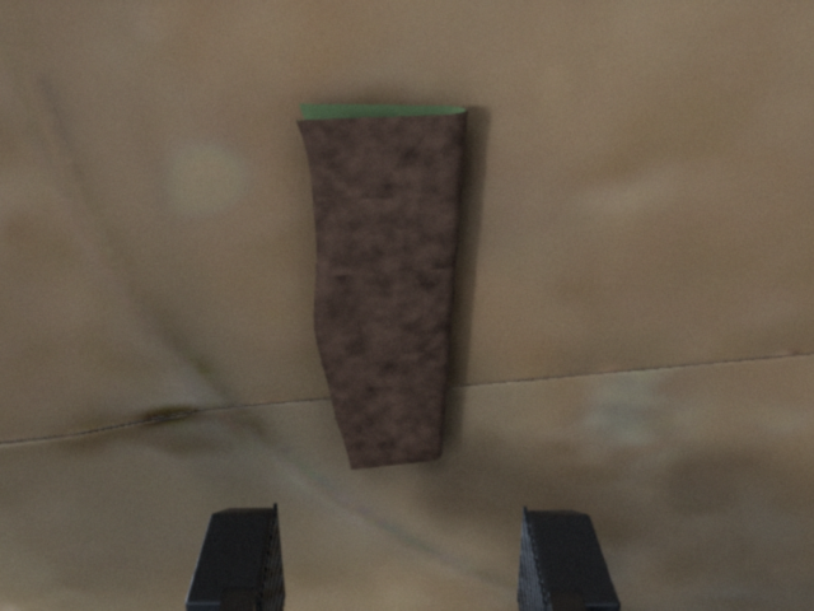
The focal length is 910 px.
What advance is still needed to bring the fingertips level with the brown sandpaper strip? I need it in m.
Approximately 0.012m
Estimate the sideways and vertical offset of the brown sandpaper strip from the gripper's line of sight. I need it in m.
Right 0.000m, up 0.034m
does the gripper need to shift right to line up with the point at <318, 250>
No
Find: distance between gripper tips and the point at <379, 192>. I need it in m.
Approximately 0.049m
how far do I still have to push forward to be even with the point at <318, 250>
I need it in m.
Approximately 0.010m
